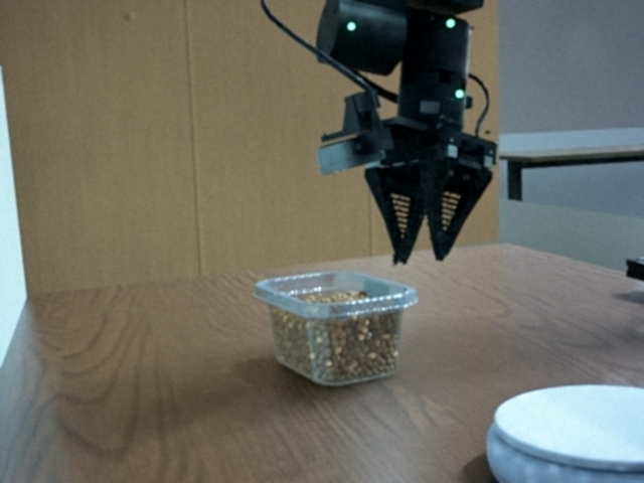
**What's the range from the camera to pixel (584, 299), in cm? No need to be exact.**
107

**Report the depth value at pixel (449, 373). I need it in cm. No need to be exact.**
79

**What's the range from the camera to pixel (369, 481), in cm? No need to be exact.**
56

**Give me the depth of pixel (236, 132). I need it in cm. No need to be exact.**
136

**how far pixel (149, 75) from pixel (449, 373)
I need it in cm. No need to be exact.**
72

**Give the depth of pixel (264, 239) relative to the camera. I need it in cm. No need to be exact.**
140

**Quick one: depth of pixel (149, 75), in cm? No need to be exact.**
130

